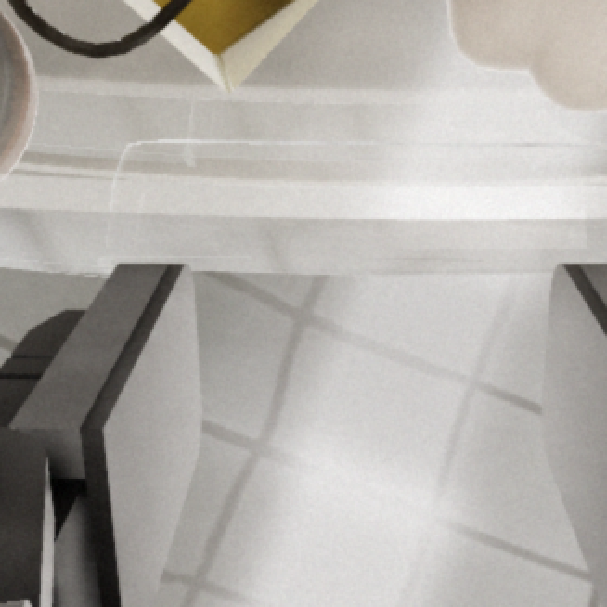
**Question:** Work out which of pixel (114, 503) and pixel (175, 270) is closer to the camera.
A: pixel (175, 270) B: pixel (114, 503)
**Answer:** B

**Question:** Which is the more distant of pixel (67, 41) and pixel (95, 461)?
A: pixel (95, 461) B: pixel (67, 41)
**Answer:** B

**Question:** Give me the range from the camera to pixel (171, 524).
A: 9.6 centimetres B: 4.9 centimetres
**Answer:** A

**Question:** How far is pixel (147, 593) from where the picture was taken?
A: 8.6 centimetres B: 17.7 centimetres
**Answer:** A

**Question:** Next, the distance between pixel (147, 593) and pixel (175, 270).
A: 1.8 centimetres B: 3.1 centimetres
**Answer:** B

